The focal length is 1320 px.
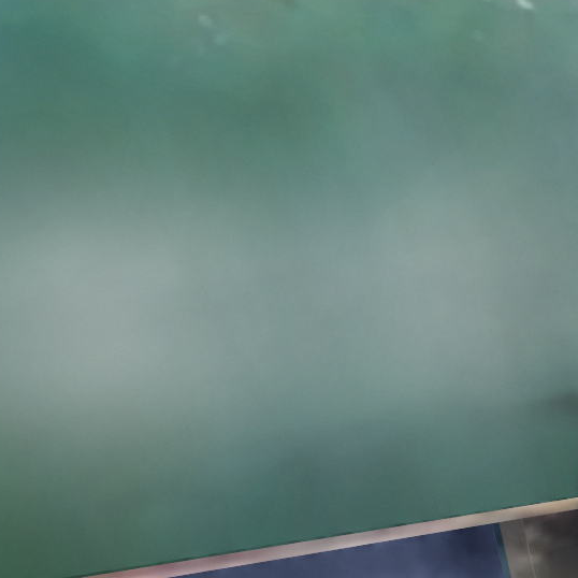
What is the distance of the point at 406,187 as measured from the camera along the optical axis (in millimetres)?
211

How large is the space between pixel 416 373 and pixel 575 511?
280 millimetres

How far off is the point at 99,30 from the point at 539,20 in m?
0.084

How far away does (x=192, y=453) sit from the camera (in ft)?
0.603

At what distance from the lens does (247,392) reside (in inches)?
7.47

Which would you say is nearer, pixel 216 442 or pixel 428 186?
pixel 216 442

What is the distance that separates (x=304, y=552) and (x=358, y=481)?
13mm

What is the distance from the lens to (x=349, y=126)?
0.207 m

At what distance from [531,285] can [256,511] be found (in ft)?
0.212

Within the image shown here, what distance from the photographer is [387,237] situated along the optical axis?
8.15 inches

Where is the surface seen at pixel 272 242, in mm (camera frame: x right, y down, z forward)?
(-2, -7, 196)

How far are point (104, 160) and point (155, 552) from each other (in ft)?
0.179

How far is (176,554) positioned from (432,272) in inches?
2.45

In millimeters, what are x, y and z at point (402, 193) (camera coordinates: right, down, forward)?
(18, -15, 210)

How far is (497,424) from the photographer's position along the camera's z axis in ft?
0.696

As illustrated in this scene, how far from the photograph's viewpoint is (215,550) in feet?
0.601

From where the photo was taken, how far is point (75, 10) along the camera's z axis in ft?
0.610

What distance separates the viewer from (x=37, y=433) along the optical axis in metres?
0.173

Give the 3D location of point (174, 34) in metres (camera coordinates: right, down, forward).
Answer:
(-0.017, -0.037, 0.194)
